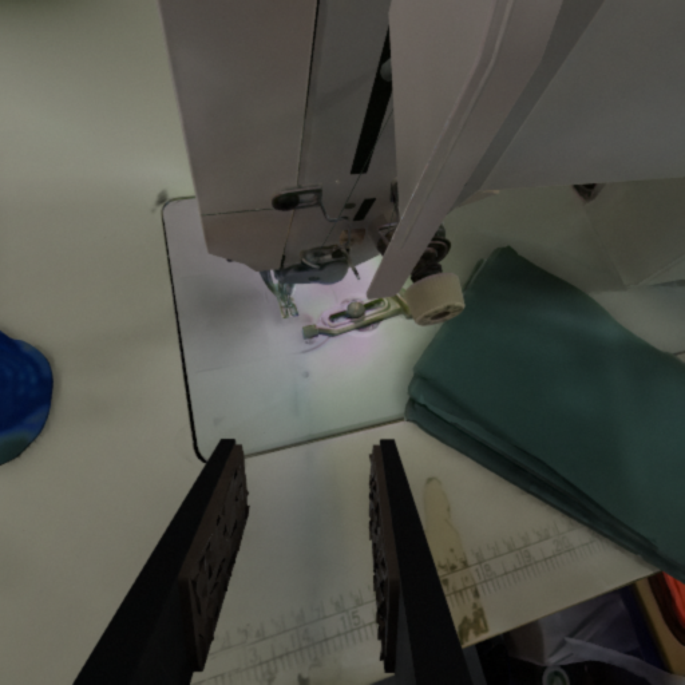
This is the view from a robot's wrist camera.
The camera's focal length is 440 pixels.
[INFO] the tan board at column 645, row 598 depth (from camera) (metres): 0.48
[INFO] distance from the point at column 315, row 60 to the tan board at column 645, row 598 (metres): 0.61
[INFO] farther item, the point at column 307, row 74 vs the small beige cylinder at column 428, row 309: small beige cylinder at column 428, row 309
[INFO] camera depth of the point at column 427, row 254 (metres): 0.16
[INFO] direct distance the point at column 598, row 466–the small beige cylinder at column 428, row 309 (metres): 0.19
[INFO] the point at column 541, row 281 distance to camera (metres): 0.31
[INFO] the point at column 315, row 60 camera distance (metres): 0.10
